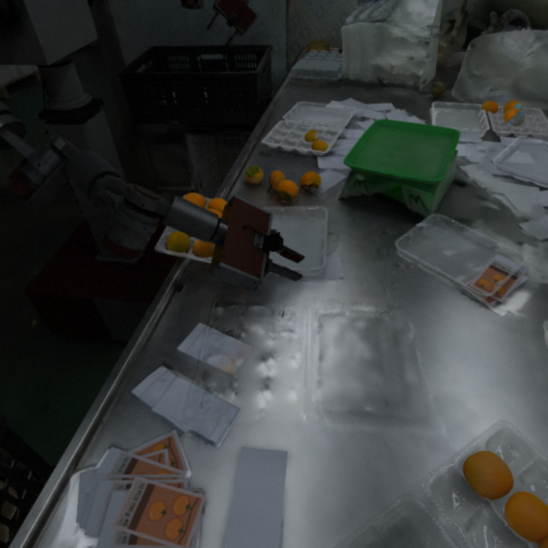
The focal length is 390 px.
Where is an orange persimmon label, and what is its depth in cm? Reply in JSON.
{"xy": [168, 505], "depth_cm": 48.7}
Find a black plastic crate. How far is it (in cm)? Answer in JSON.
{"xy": [247, 103], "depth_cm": 165.1}
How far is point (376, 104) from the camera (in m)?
1.416
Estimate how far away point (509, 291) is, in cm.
72.4
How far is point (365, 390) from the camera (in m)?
0.604
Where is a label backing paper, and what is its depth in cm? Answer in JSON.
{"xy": [249, 515], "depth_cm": 47.7}
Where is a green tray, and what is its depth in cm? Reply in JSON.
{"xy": [402, 157], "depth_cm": 92.2}
